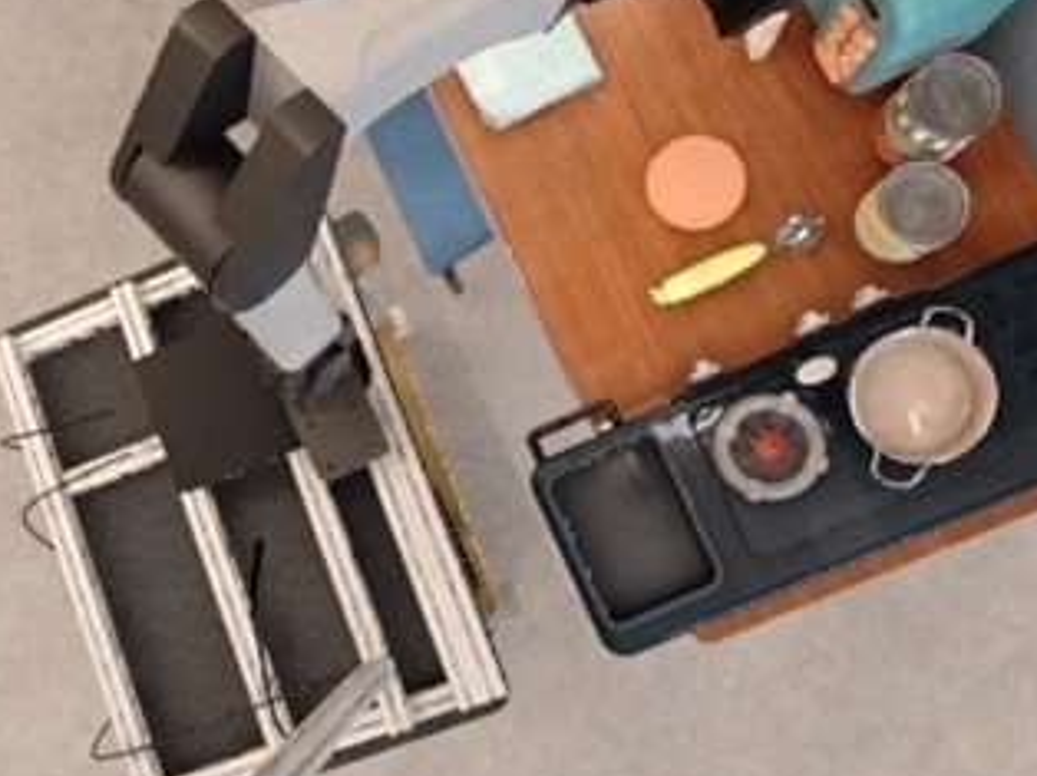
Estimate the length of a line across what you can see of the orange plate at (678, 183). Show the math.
Actual size ≈ 8.0 cm
Edges: (648, 181), (746, 181)
Apparent size = 746 - 648 = 98 px
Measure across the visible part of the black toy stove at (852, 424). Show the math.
Actual size ≈ 19.0 cm
Edges: (807, 314), (902, 544)
Apparent size = √((902 - 807)² + (544 - 314)²) = 249 px
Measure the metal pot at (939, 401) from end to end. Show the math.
Actual size ≈ 9.9 cm
Edges: (886, 337), (957, 455)
Apparent size = √((957 - 886)² + (455 - 337)²) = 138 px
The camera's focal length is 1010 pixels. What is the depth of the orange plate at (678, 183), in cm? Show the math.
Depth = focal length × actual size / apparent size = 1010 × 8.0 / 98 = 82.4 cm
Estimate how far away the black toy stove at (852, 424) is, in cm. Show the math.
Depth = focal length × actual size / apparent size = 1010 × 19.0 / 249 = 77.1 cm
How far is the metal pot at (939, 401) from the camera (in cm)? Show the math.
Depth = focal length × actual size / apparent size = 1010 × 9.9 / 138 = 72.5 cm
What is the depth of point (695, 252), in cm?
85.0
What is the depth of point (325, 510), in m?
0.88
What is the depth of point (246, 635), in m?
0.89
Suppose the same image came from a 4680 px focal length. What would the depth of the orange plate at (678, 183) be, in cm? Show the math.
Depth = focal length × actual size / apparent size = 4680 × 8.0 / 98 = 382.0 cm
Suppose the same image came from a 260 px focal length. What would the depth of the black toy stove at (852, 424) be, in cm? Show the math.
Depth = focal length × actual size / apparent size = 260 × 19.0 / 249 = 19.8 cm
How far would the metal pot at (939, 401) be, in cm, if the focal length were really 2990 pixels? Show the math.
Depth = focal length × actual size / apparent size = 2990 × 9.9 / 138 = 214.5 cm
